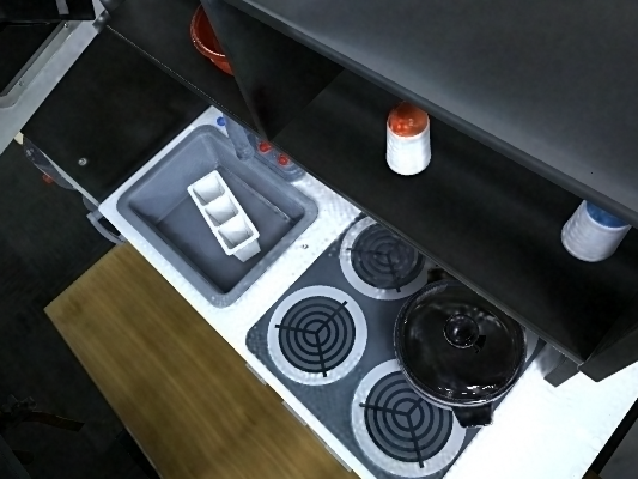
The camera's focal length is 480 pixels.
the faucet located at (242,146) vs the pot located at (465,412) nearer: The pot
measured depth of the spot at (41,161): 73 cm
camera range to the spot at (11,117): 48 cm
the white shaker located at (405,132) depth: 34 cm
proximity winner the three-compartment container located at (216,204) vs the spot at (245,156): The spot at (245,156)
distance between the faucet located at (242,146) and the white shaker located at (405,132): 25 cm
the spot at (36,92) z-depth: 49 cm
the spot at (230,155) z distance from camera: 71 cm
